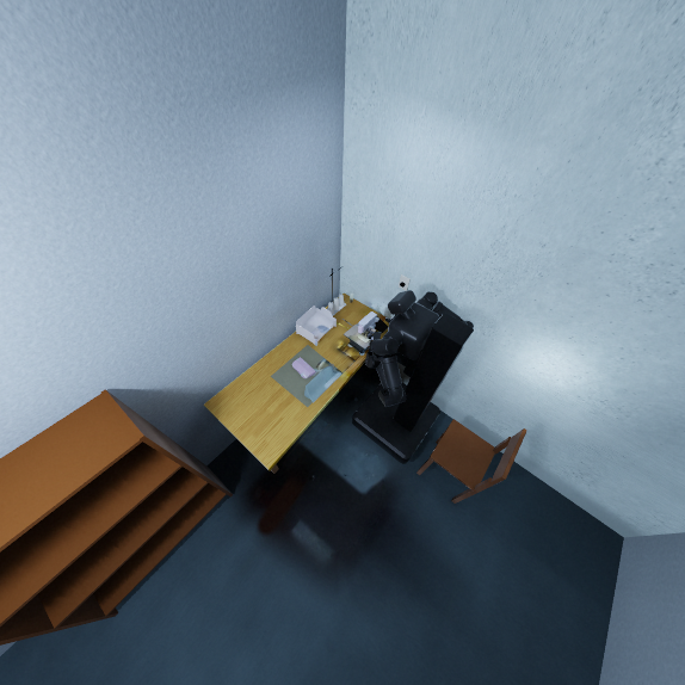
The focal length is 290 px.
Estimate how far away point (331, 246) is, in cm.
205.7
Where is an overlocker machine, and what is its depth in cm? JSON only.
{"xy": [359, 338], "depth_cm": 205.4}
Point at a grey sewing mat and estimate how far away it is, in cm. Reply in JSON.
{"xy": [285, 375], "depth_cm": 195.4}
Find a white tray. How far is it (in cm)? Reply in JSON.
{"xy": [322, 319], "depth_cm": 224.0}
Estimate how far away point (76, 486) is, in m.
1.056
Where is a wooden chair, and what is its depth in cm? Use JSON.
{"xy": [463, 444], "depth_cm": 209.6}
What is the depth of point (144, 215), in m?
1.049
